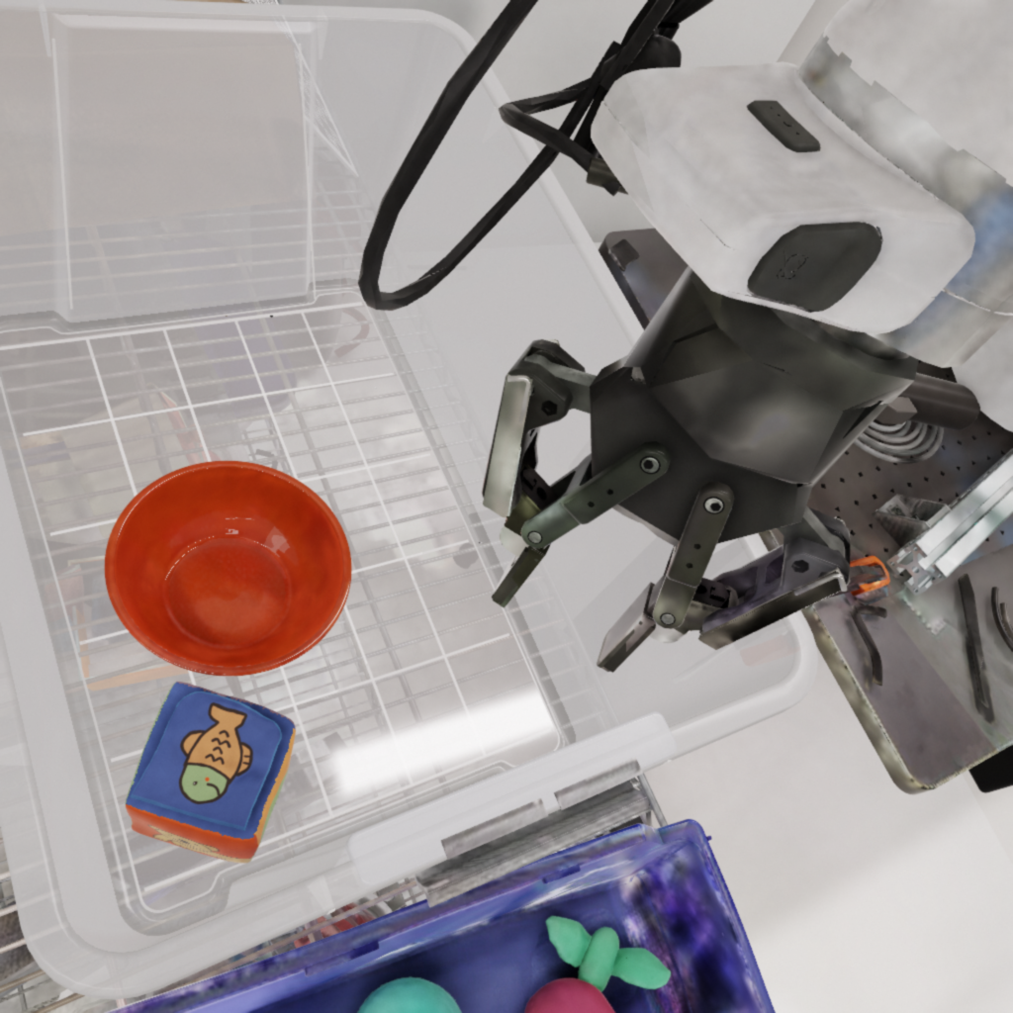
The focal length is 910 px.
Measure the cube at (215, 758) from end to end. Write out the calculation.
True size ≈ 9.7 cm
Opposite edges: (184, 848), (237, 698)
Size in pixels = √((237 − 184)² + (848 − 698)²) = 159 px
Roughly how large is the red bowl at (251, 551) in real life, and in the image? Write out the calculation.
True size ≈ 15.9 cm
Opposite edges: (104, 568), (351, 568)
Size in pixels = 351 − 104 = 247 px
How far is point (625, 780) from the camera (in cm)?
41.4
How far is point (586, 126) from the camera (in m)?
0.34
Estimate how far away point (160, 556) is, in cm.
64.0
